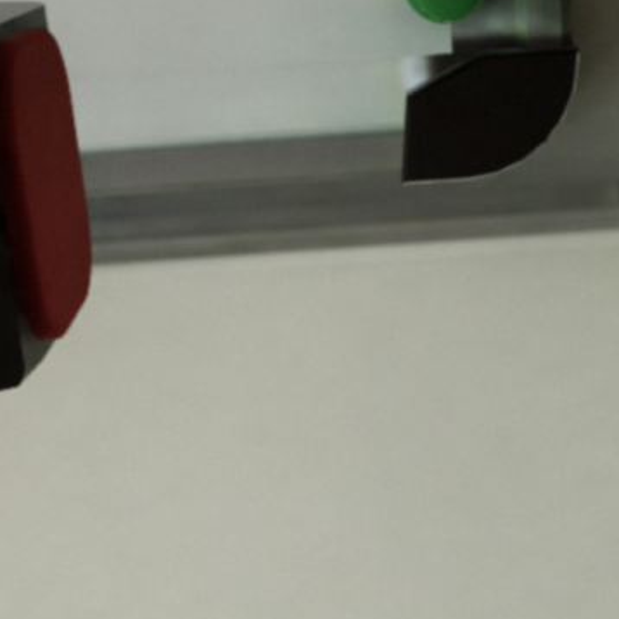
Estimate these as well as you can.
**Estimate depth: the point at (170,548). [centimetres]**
28.7 cm.

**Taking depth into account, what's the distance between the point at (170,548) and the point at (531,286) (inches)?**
4.0 in.

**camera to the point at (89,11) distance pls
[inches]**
9.1 in.

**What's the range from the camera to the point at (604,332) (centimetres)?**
26.4 cm.

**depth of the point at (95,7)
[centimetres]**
23.0 cm.

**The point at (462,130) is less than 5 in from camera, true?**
Nope.

